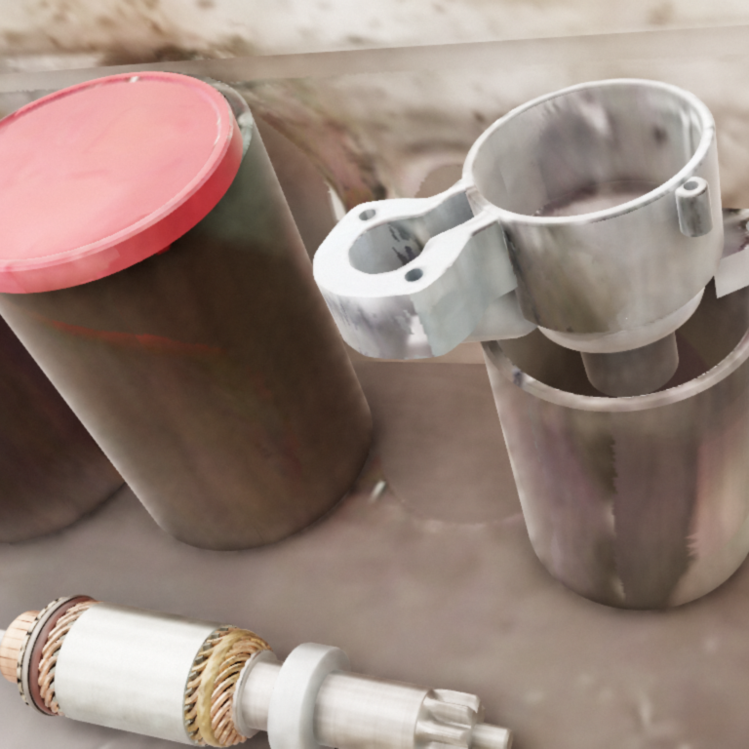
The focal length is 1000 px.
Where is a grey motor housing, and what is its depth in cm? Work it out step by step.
Pixel: (591, 237)
Edges: (406, 359), (718, 167)
Span in the image = sqrt((718 - 406)^2 + (359 - 167)^2) = 366 px
Real span ≈ 10.4 cm
Depth = focal length * real span / span in the image = 1000 * 10.4 / 366 = 28.4 cm
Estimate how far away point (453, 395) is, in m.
0.475
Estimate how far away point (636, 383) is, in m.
0.340
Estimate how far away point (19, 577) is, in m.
0.447
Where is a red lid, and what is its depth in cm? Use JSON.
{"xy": [127, 172], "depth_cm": 32.2}
